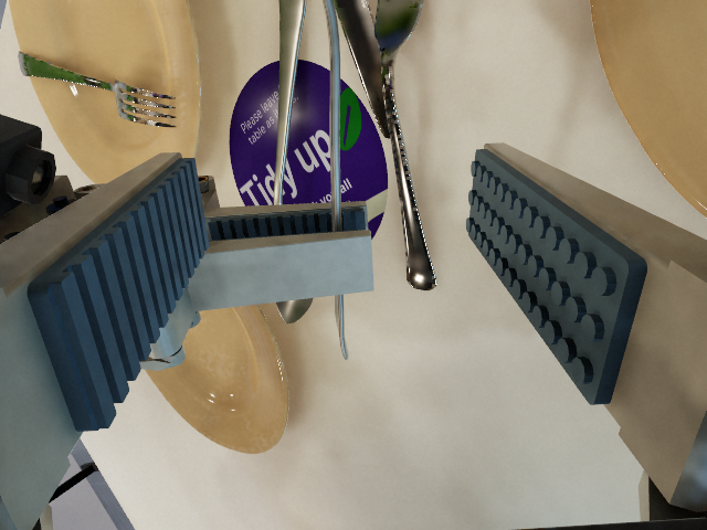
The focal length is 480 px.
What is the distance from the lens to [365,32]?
0.23 m

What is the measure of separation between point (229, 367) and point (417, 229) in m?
0.25

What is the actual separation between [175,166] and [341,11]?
0.18 metres

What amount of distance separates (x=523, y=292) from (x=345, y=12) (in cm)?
20.5

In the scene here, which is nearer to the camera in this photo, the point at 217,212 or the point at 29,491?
the point at 29,491

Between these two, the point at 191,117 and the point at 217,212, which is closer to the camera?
the point at 217,212

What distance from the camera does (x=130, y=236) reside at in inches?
2.45

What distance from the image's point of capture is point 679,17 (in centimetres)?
15.0

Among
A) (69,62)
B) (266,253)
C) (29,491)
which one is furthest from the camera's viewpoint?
(69,62)

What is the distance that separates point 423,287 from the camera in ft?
0.88

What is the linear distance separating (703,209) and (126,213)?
17.9cm

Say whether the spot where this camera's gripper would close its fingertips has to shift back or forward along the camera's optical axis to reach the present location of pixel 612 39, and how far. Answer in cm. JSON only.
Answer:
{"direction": "forward", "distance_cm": 5.6}

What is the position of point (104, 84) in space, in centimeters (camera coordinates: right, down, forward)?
(-18.9, -13.7, 36.0)

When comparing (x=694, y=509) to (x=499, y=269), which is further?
(x=499, y=269)

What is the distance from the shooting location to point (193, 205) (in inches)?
3.60

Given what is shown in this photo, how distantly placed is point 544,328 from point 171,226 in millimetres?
61

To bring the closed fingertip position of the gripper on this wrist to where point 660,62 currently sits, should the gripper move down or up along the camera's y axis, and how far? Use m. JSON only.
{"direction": "up", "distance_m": 0.050}

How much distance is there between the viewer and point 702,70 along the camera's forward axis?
5.98 inches

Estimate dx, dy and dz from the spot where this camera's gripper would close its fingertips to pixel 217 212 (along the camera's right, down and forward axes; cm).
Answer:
(-4.4, -0.3, 6.5)

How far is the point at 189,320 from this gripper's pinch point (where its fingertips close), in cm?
7.2

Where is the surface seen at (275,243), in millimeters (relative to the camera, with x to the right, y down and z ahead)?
(-24, -7, 145)

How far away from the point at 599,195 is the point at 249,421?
1.294ft

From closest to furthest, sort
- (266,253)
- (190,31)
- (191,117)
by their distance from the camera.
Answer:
(266,253) < (190,31) < (191,117)

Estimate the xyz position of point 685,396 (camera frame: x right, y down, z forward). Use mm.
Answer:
(30, 12, 43)

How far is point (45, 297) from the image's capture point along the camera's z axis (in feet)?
0.15

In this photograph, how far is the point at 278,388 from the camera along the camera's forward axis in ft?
1.17

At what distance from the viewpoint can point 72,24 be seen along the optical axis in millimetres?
366
